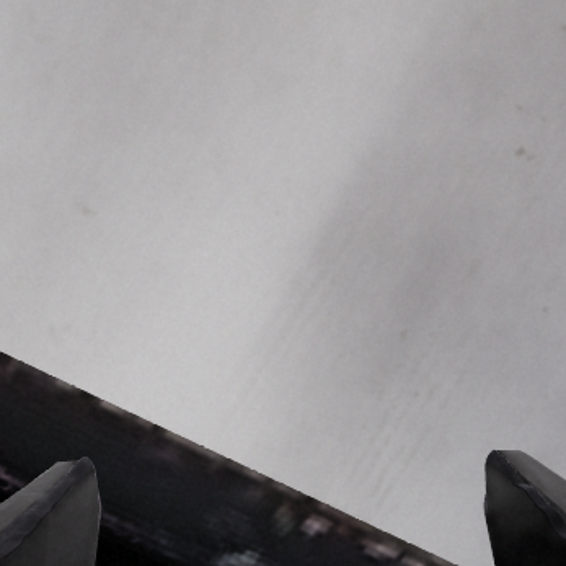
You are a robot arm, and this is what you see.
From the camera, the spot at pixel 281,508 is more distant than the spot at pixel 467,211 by 4.0 cm.
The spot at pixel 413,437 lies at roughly 24.4 cm from the camera.
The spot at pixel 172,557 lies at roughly 26.8 cm from the camera.
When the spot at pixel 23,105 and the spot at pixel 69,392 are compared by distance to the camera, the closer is the spot at pixel 23,105.
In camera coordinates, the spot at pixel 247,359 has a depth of 23.5 cm.
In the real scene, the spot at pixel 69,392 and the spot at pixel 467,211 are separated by 11.5 cm, point to point.
